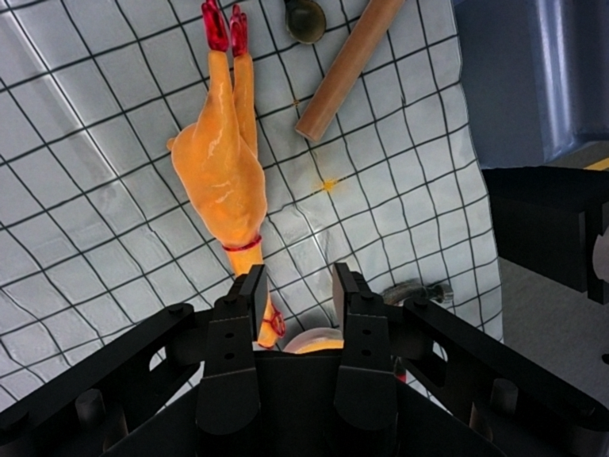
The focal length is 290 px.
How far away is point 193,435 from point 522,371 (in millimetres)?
79

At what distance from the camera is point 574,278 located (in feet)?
1.522

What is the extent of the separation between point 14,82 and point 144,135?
0.100 m

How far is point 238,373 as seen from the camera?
0.065 m

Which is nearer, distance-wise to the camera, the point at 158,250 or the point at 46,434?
the point at 46,434

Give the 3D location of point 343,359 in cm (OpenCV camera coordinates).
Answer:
(1.0, 3.2, 7.3)

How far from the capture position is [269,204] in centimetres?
31.4

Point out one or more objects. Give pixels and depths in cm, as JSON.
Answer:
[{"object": "orange rubber chicken", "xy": [227, 163], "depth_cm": 23.0}, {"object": "wooden rolling pin", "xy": [338, 87], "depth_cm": 27.3}, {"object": "dark spoon", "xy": [308, 14], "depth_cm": 27.0}]

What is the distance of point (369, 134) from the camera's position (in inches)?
12.44

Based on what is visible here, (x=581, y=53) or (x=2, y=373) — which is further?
(x=581, y=53)

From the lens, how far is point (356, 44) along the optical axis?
10.52 inches

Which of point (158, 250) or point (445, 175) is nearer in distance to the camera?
point (158, 250)

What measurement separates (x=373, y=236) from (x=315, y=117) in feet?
0.501

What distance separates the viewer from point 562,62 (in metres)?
0.388

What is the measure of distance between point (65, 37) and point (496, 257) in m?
0.514

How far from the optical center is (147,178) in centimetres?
28.1

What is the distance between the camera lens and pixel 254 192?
255 mm

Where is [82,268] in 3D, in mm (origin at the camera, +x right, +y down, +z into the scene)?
(-220, 40, 291)
